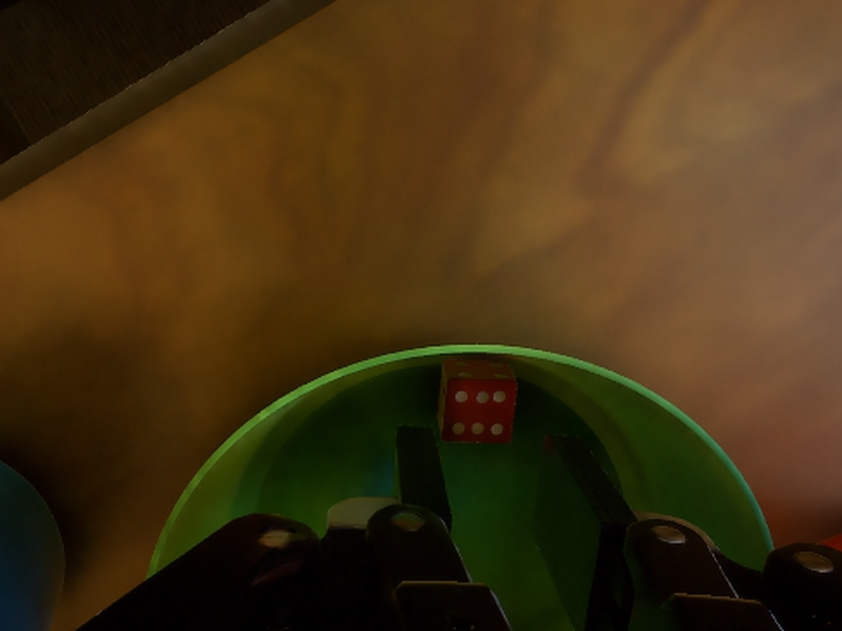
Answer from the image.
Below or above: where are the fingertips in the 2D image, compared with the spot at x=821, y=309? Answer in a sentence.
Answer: In the 2D image, the fingertips are below the spot at x=821, y=309.
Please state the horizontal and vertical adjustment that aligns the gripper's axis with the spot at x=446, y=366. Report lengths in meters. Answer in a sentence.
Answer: In the gripper's frame, pointing the fingers straight at the spot at x=446, y=366 calls for a shift of 0.005 m left and 0.015 m up.
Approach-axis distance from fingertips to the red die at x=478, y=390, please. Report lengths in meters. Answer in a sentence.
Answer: Ignoring sideways offset, the red die at x=478, y=390 is ahead of the fingertips along the approach axis by 0.014 m.
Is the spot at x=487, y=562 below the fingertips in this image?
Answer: Yes.
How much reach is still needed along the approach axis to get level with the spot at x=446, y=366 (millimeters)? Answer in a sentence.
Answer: The remaining forward travel before the fingers are even with the spot at x=446, y=366 is 23 mm.
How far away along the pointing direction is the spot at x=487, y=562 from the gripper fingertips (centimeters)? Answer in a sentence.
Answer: In the gripper's forward direction, the gap from the tips to the spot at x=487, y=562 measures 2.8 cm.
